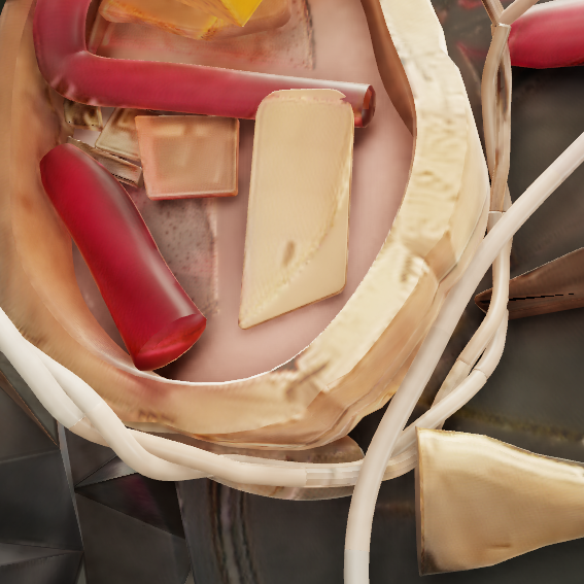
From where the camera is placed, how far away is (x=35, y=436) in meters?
0.159

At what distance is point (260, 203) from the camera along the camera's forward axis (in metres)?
0.167

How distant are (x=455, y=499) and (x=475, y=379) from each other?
0.091 feet

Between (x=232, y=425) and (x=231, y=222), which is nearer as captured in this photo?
(x=232, y=425)

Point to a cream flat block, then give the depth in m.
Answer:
[310,190], 0.164 m

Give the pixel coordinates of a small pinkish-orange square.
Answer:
[213, 155]

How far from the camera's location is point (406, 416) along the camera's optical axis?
145 millimetres

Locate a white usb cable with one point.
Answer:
[470,280]

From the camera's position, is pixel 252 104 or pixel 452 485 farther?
pixel 252 104

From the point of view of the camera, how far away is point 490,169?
192mm

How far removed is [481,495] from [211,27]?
131 millimetres

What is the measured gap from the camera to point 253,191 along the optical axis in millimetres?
167

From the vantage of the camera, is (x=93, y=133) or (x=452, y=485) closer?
(x=452, y=485)

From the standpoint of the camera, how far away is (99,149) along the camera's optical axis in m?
0.193

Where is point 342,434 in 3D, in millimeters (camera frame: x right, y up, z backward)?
(10, -29, -156)

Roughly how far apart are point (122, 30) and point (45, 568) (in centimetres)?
13.9

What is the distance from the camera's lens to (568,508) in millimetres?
144

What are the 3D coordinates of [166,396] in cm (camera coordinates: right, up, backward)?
(-2.4, -2.0, -14.5)

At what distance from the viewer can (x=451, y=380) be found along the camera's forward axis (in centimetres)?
16.4

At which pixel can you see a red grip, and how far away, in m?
(152,334), 0.156 m

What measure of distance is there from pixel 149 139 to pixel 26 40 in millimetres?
40
